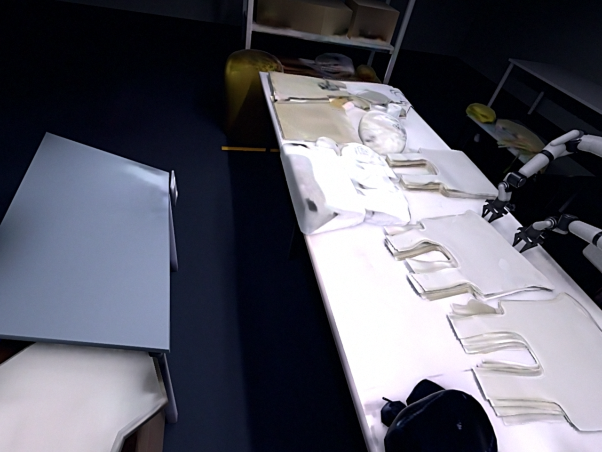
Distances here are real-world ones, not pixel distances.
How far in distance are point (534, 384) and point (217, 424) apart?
1266 millimetres

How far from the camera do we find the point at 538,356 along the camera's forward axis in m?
1.196

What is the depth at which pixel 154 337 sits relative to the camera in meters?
1.058

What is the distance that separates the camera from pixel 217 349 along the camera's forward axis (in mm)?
1781

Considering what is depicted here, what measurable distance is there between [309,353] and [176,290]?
854 millimetres

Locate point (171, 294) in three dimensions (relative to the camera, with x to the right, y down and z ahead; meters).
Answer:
(-0.748, 0.396, 1.973)

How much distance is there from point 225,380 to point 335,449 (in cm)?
60.0

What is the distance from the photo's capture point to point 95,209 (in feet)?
4.571

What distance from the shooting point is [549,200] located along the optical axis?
118.10 inches

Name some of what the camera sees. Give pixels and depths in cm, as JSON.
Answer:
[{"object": "beige flat sheet", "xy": [299, 119], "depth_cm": 222.6}]

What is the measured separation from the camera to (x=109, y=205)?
1420mm

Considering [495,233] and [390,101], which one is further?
[390,101]

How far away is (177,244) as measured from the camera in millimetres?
2254

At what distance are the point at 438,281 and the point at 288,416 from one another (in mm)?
941

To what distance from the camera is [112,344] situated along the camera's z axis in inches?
40.22

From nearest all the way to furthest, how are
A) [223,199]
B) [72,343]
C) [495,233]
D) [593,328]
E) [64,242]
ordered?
[72,343] → [64,242] → [593,328] → [495,233] → [223,199]

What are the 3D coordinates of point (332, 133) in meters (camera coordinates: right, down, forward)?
(0.197, -0.580, 2.149)

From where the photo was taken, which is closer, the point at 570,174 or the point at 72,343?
the point at 72,343
